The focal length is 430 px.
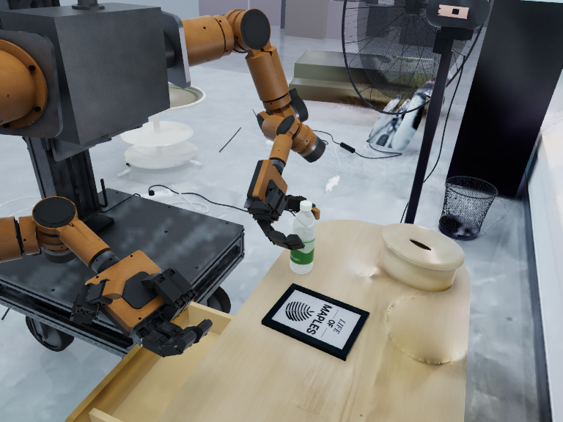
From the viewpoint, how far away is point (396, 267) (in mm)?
1114

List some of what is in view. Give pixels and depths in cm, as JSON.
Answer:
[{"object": "round tiered stand", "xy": [162, 143], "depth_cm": 256.8}, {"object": "black mesh waste bin", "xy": [449, 228], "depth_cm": 224.9}, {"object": "clear water bottle", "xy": [308, 235], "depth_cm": 106.4}]

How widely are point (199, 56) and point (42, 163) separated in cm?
54.4

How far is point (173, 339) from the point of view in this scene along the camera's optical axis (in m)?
0.694

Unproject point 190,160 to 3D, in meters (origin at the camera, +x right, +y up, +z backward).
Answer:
(-0.588, 0.324, -2.740)

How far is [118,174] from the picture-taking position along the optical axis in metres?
2.629

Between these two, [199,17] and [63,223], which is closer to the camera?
[63,223]

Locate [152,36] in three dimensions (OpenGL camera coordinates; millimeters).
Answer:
(-332, 448, -1091)

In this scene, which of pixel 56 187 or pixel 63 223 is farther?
pixel 56 187

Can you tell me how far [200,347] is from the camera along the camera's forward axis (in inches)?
40.96

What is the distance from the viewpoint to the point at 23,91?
30.93 inches

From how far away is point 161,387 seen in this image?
938 mm

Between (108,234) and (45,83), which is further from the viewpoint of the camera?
(108,234)

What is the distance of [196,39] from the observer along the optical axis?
1.234 meters

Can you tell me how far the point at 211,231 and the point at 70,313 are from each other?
47.6 cm

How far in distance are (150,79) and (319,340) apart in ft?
2.579

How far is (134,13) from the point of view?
1018mm

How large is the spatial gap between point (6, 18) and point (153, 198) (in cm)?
153.2
